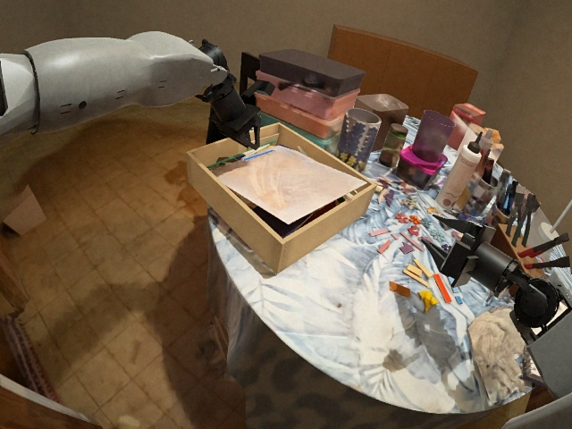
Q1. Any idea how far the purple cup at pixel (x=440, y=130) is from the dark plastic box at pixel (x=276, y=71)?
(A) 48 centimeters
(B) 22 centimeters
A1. (A)

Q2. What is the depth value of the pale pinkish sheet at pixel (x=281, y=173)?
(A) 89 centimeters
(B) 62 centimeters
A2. (B)

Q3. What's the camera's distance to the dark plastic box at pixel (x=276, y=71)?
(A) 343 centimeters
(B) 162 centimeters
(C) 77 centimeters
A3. (C)

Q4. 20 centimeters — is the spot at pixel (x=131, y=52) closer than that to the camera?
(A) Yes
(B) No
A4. (B)

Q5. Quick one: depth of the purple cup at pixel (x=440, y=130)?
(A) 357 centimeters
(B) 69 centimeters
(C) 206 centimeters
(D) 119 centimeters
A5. (B)

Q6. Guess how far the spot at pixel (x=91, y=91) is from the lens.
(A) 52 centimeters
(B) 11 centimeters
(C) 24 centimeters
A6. (C)

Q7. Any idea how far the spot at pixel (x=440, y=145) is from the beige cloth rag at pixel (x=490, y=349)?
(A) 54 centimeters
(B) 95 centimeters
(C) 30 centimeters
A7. (A)

